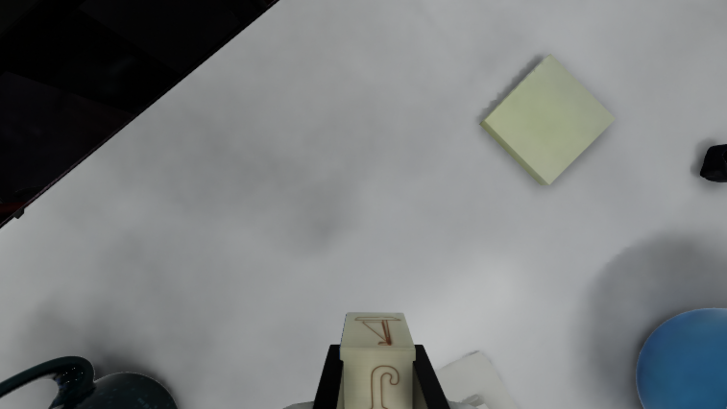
What's the distance from my viewpoint to the surface at (597, 262), in mm? Answer: 195 mm
How far is the wooden letter cube @ (369, 350) from where the picture was taken, in mm? Answer: 86 mm
What's the camera depth reading for the yellow sticky notes @ (552, 136), in mm? Answer: 184 mm
